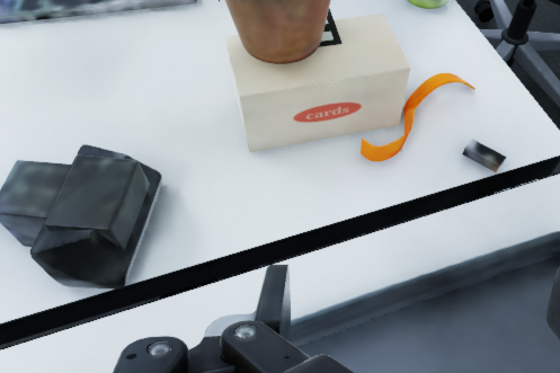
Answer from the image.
Hey, is the hand aimed at the wooden box @ [322, 95] to within about 3cm? (Y/N)
N
Estimate how much forward motion is left before the fingertips come level with the wooden box @ [322, 95]. Answer in a sentence.
Depth-wise, along the approach, the wooden box @ [322, 95] lies in front of the fingers by 23.8cm.
Please give the horizontal and the vertical move that line up the jaws with the spot at [430, 299]. Answer in a sentence.
To aim the arm at the spot at [430, 299], jog it 4.2cm to the right and 8.8cm down.
is the spot at [132, 37] more right than the gripper fingers
(Y/N)
N
Along the gripper's pointing direction, how far is the fingertip plane from the spot at [426, 243]? Answer in a sentence.
The remaining forward travel before the fingers are even with the spot at [426, 243] is 17.4cm.
Is it a move to the right to line the TCP up with the spot at [426, 243]? (Y/N)
Y
